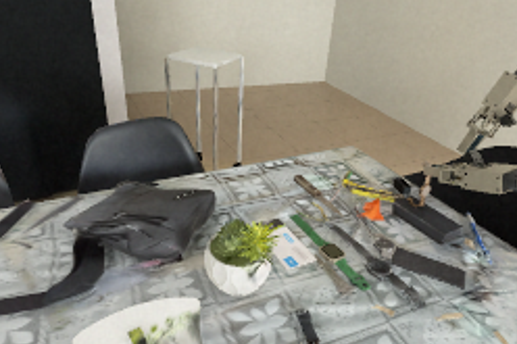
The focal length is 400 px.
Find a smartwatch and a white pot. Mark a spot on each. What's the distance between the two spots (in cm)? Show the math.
Smartwatch: pixel (336, 259), depth ≈ 81.1 cm
White pot: pixel (242, 255), depth ≈ 66.3 cm
Offset across the image ≈ 18.1 cm
Depth offset = 81.1 − 66.3 = 14.8 cm
Total distance = √(offset across the image² + depth offset²) = √(18.1² + 14.8²) = 23.4 cm
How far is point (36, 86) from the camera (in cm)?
202.2
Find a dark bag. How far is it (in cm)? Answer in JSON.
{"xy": [180, 213], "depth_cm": 79.7}
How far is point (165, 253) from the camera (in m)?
0.770
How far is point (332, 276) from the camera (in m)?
0.779
